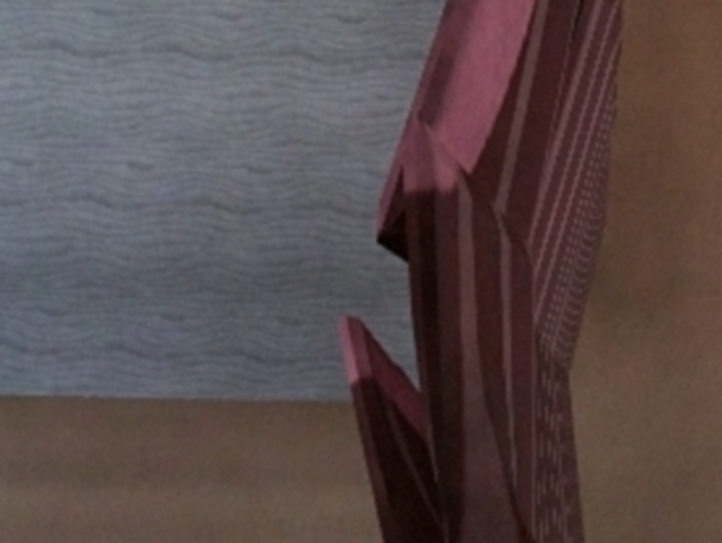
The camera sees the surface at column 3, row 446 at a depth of 818 mm.
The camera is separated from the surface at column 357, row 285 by 685 mm.
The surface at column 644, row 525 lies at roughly 752 mm from the camera.
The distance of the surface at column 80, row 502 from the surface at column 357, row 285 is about 246 mm.
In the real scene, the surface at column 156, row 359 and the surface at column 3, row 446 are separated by 159 mm, point to point.
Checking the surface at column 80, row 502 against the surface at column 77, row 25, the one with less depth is the surface at column 77, row 25.
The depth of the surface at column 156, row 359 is 712 mm.
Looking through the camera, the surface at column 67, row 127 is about 701 mm away.
